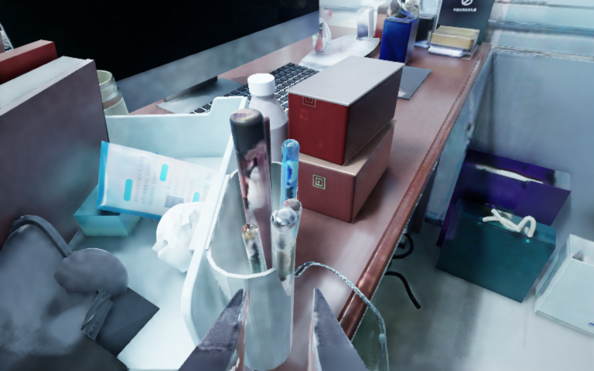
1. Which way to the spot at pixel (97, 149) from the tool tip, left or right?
left
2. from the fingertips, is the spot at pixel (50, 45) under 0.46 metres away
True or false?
True
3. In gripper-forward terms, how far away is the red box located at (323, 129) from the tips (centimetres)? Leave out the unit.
29.3
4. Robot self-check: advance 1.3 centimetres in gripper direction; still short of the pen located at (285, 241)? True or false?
True
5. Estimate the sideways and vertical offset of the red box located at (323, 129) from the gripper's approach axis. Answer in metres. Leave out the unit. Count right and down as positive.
0.033, 0.057
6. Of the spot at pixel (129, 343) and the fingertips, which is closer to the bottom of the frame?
The spot at pixel (129, 343)
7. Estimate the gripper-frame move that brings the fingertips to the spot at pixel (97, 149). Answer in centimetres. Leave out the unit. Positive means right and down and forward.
-15.2, 3.0, 17.6
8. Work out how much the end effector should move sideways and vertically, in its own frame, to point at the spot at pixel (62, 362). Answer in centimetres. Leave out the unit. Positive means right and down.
-10.3, 6.8
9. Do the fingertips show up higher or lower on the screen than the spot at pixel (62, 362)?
Higher
